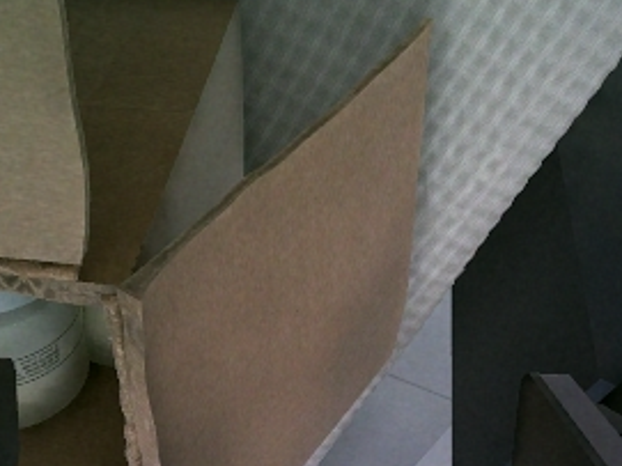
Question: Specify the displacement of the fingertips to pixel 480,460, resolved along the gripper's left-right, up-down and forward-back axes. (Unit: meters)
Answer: right 0.121 m, then down 0.184 m, then forward 0.327 m

